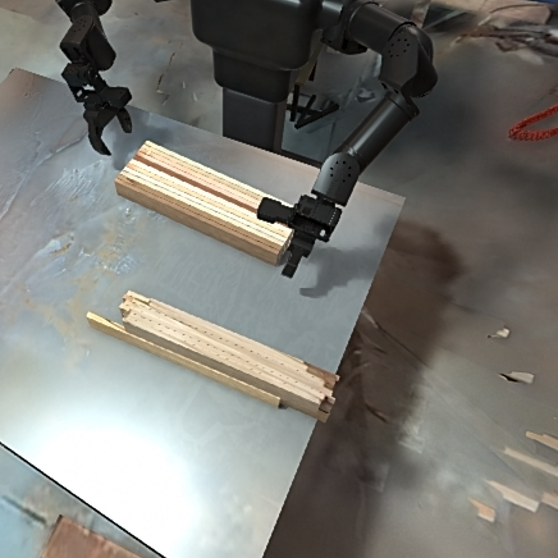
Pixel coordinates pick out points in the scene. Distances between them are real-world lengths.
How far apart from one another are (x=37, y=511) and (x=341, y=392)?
3.999 feet

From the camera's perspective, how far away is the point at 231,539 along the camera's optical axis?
1.248 metres

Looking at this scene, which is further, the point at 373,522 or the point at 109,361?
the point at 373,522

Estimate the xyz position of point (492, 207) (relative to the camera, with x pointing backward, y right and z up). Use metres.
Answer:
(-2.659, 0.896, 0.299)

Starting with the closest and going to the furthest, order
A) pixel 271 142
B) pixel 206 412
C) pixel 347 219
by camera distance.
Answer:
pixel 206 412, pixel 347 219, pixel 271 142

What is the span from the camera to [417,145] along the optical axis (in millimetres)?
2809

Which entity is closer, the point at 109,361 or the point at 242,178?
the point at 109,361

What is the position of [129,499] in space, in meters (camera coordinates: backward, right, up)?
(-1.267, -0.333, -0.493)

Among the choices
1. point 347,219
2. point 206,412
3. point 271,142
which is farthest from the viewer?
point 271,142

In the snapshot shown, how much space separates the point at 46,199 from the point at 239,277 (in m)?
0.624

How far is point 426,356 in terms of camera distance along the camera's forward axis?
7.501 feet

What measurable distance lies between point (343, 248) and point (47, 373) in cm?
85.4

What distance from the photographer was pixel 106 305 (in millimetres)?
1513

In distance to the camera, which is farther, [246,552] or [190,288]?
[190,288]

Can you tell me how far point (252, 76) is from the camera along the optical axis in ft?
5.457

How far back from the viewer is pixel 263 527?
1.267m

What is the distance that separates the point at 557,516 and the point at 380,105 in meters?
1.552

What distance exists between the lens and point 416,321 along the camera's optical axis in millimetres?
2356

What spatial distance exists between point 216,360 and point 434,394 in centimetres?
115.3

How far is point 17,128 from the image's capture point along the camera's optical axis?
180.7 centimetres

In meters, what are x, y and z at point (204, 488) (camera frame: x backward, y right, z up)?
(-1.297, -0.170, -0.471)

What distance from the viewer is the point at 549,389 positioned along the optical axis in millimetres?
2261

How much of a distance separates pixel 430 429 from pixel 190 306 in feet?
3.557
